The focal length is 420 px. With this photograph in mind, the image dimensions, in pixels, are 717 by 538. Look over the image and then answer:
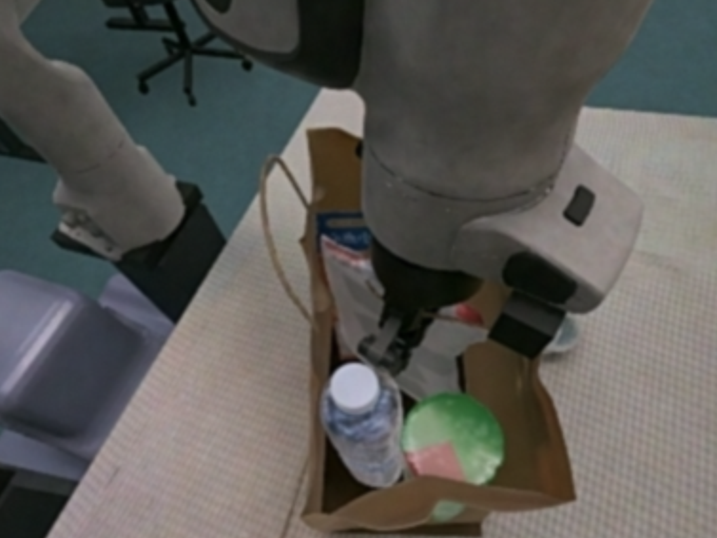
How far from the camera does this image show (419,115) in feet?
0.512

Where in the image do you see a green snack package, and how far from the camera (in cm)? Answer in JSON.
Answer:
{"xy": [434, 428], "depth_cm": 26.9}

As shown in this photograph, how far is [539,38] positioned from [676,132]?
740 millimetres

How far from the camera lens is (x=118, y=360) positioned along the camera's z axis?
2.300 ft

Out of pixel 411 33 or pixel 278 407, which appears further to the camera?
pixel 278 407

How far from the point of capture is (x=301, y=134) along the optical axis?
829mm

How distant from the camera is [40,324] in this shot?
594 mm

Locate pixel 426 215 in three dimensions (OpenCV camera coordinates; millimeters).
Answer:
(28, -19, 182)

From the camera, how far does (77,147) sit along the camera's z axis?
55.1cm

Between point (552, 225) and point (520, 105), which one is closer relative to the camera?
point (520, 105)

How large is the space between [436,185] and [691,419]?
0.470m

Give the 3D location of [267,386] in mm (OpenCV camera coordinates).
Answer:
(-120, 159, 522)

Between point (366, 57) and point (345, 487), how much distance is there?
422 mm

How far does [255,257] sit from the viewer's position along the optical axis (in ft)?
2.164

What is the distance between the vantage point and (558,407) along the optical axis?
465mm

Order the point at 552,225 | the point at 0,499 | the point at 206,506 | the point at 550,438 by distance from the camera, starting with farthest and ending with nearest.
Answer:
the point at 0,499 > the point at 206,506 > the point at 550,438 > the point at 552,225

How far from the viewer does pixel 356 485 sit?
1.427ft

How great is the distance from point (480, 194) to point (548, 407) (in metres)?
0.126
